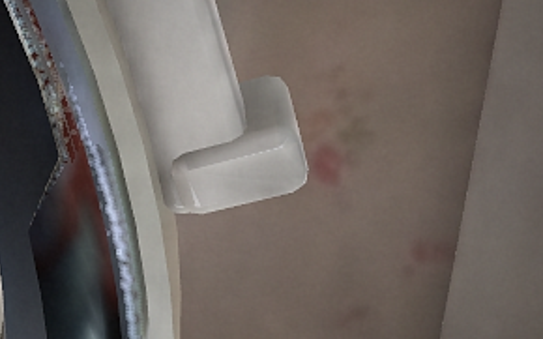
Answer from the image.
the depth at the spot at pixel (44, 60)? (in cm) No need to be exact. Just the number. 8
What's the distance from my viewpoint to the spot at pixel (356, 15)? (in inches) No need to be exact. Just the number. 25
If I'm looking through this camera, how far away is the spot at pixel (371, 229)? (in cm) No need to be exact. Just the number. 58
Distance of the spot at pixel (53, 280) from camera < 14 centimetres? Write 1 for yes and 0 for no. 1
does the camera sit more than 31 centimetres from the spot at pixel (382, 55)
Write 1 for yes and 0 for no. 1
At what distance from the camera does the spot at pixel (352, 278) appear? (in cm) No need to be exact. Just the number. 57
